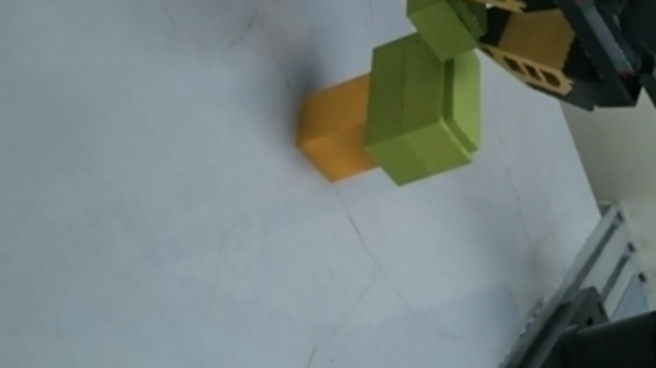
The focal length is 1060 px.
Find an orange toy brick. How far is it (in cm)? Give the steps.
Position in the image: (334, 120)
Endpoints: (331, 86), (340, 179)
Size in the image = √((340 − 331)² + (179 − 86)²) = 93 px
Actual size ≈ 4.5 cm
Distance from the camera = focal length × actual size ÷ size in the image = 1060 × 4.5 ÷ 93 = 51.3 cm
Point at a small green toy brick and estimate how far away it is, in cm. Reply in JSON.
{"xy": [441, 20], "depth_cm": 45.2}
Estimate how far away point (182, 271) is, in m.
0.389
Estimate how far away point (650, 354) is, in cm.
63.2
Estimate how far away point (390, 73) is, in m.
0.490
